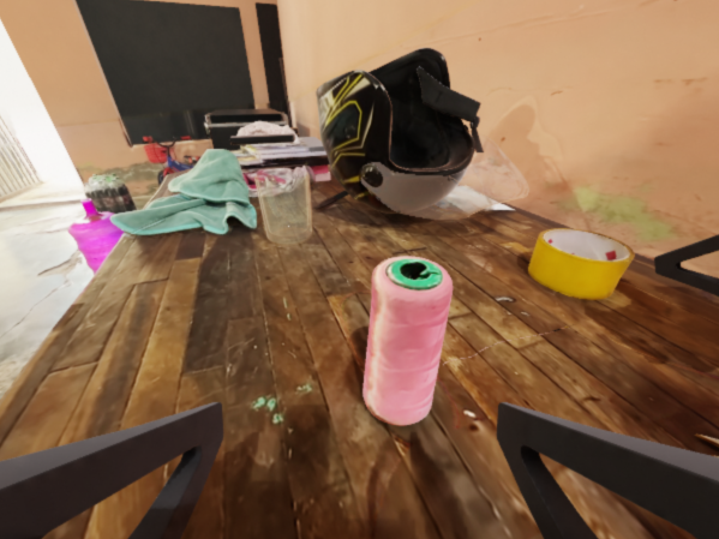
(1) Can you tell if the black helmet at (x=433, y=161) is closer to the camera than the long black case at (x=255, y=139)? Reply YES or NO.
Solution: YES.
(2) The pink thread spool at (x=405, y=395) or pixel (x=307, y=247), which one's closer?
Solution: pink thread spool at (x=405, y=395)
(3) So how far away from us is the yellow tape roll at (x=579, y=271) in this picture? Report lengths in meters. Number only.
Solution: 0.317
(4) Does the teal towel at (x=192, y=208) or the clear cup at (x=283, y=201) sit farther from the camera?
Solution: teal towel
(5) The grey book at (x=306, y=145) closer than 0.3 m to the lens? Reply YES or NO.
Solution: NO.
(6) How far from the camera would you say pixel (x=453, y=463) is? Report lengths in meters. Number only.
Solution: 0.182
